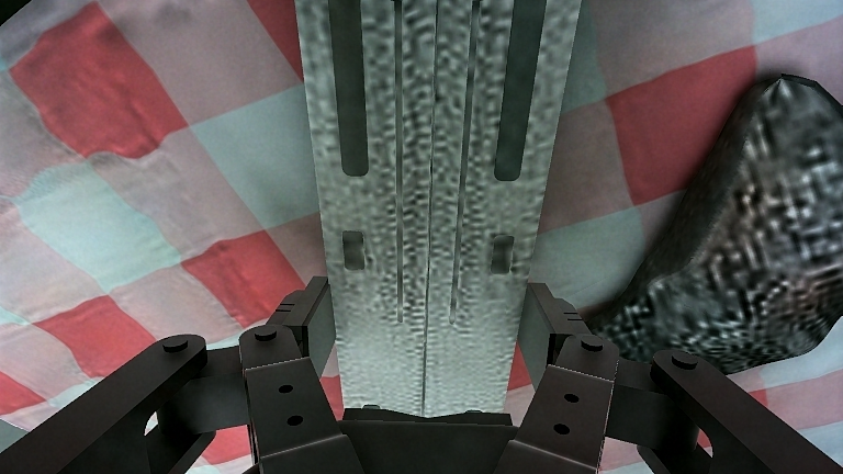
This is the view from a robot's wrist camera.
**Does the spot at pixel (288,143) sit on the left-hand side of the gripper in this picture?
(A) No
(B) Yes**
B

**How should I move, left or right, to get my gripper in line with the spot at pixel (637,215)?
(A) left
(B) right**
B

**I need to line up with the spot at pixel (307,225). How far sideways?
(A) 1.7 in to the left
(B) 1.7 in to the right**
A

**Estimate depth: the spot at pixel (288,143).
(A) 14.8 in
(B) 9.4 in
(C) 3.8 in
(D) 5.9 in**
D

